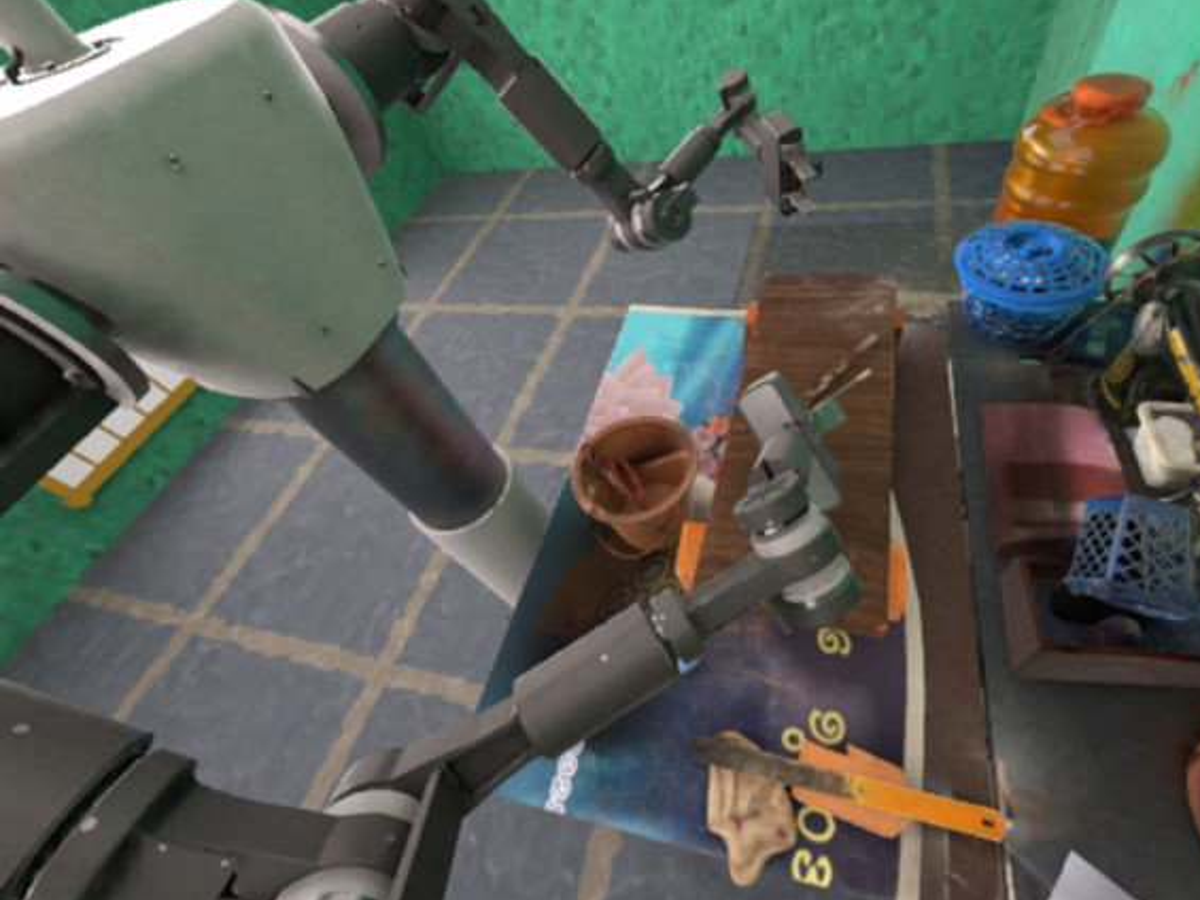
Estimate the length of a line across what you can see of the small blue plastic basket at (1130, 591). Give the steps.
True size ≈ 12.5 cm
Edges: (1144, 615), (1172, 503)
Apparent size = sqrt((1172 - 1144)^2 + (615 - 503)^2) = 115 px
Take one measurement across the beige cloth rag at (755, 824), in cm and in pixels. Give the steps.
True size ≈ 9.5 cm
Edges: (707, 824), (796, 824)
Apparent size = 796 - 707 = 89 px
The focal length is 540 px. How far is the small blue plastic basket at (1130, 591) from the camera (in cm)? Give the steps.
Distance = focal length * true size / apparent size = 540 * 12.5 / 115 = 58.7 cm
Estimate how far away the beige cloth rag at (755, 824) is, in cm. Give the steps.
Distance = focal length * true size / apparent size = 540 * 9.5 / 89 = 57.6 cm
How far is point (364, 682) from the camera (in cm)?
159.4
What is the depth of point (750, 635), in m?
0.71
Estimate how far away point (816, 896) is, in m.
1.14
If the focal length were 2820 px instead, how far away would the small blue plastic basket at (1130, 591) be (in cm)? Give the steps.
Distance = focal length * true size / apparent size = 2820 * 12.5 / 115 = 306.5 cm
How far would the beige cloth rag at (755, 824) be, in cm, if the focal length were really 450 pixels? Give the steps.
Distance = focal length * true size / apparent size = 450 * 9.5 / 89 = 48.0 cm
